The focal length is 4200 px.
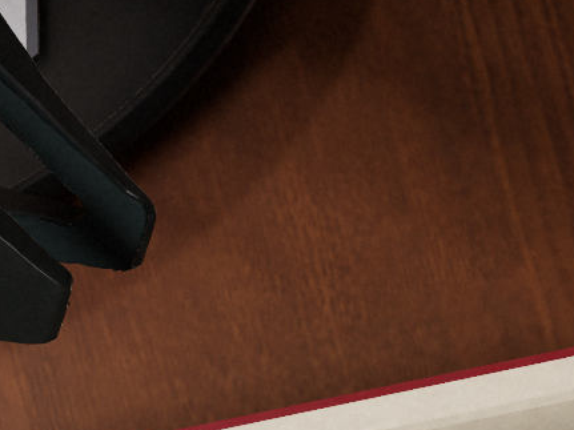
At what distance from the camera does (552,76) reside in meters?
1.151

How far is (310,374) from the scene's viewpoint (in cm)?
108.9

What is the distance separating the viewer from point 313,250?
1.117 meters

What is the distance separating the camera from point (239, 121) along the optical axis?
1.150 metres

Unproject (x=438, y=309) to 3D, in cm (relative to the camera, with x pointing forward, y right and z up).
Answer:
(110.0, 4.0, -2.5)

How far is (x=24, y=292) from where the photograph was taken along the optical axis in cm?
78.3

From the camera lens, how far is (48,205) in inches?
32.42

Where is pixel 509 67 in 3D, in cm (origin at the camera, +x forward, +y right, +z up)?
(115.5, 6.1, 4.1)

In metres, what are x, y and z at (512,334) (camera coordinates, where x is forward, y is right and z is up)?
(1.092, 0.058, -0.031)

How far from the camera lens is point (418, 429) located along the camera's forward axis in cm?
97.8

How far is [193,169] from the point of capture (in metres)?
1.140

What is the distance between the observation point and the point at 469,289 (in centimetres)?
110.3
